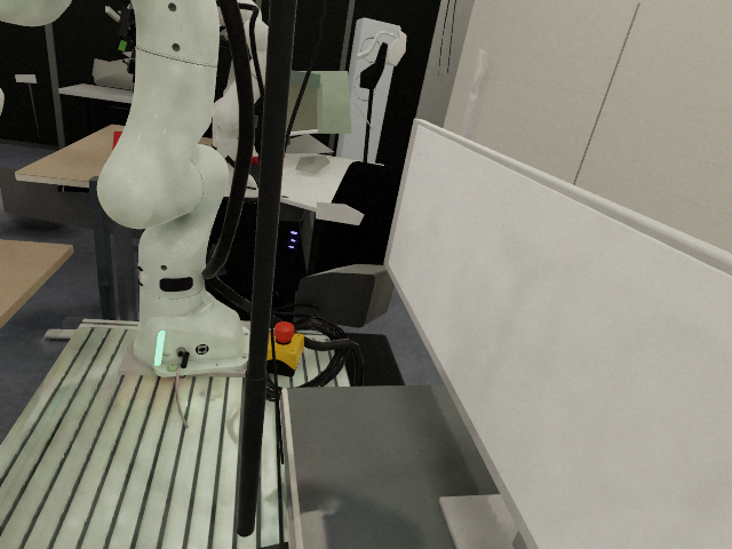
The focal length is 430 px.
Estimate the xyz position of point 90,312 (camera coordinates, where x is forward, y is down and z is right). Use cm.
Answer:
(213.6, 18.9, -135.8)

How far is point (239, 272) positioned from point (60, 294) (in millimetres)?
1019

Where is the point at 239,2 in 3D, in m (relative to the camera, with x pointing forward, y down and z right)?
(1.640, -1.030, -0.479)

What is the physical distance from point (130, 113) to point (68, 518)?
0.55m

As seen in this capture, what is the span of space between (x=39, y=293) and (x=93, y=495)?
209.1 cm

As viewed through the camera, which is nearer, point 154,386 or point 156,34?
point 156,34

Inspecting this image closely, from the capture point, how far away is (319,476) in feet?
2.01

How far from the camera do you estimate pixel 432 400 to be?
31.54 inches

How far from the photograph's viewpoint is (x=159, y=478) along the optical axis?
0.62 meters

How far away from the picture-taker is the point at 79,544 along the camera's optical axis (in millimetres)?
524

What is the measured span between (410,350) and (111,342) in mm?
1696

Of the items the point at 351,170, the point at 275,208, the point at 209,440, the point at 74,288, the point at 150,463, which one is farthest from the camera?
the point at 74,288

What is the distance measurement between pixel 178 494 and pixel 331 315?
58.5cm

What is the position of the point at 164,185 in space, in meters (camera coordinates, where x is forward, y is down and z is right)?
(0.621, -0.127, -0.290)

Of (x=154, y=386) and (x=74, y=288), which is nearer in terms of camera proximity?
(x=154, y=386)

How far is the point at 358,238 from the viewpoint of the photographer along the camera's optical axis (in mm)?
1387

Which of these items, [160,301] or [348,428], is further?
[160,301]

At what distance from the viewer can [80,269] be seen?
247.8 cm

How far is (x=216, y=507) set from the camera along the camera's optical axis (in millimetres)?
596

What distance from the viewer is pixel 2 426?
1486 mm

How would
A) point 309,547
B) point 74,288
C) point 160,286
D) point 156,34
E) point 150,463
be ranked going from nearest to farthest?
point 309,547 < point 156,34 < point 150,463 < point 160,286 < point 74,288

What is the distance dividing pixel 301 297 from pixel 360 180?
0.44 meters

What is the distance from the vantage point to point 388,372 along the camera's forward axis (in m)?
1.40
